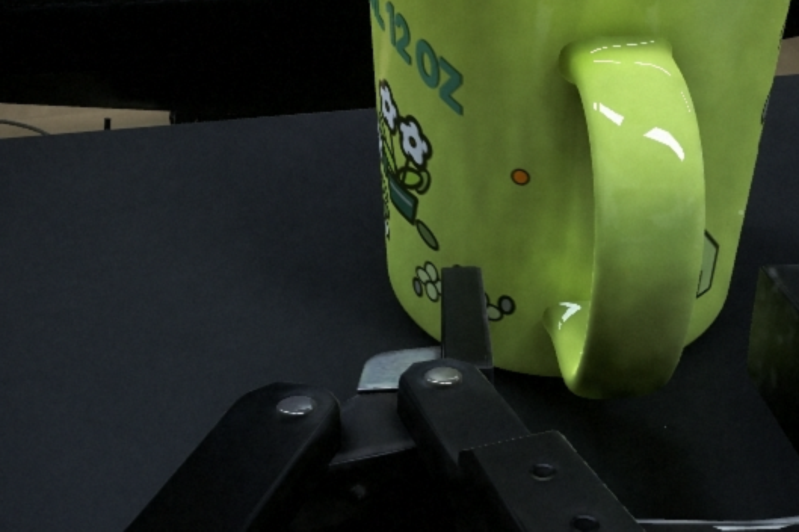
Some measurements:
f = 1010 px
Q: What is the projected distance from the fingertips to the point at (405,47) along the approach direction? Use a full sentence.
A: Ignoring sideways offset, the point at (405,47) is ahead of the fingertips along the gripper's pointing direction by 0.028 metres.
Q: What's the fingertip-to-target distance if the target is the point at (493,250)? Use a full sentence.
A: The separation between the fingertips and the point at (493,250) measures 0.032 metres.
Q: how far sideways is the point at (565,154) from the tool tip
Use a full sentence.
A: Laterally, the point at (565,154) lies away from the gripper tips by 0.008 metres to the left.
